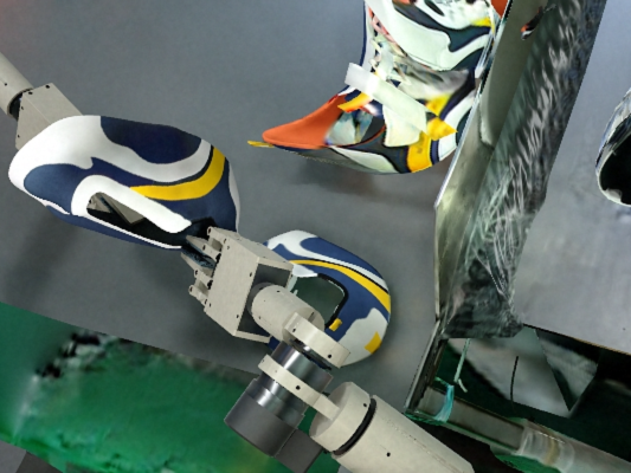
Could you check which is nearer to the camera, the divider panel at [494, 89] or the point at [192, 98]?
the divider panel at [494, 89]
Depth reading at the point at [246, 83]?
2.20 metres
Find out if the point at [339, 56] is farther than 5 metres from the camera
no
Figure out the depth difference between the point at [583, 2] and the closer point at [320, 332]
0.38 metres
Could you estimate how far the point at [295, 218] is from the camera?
2.08 metres
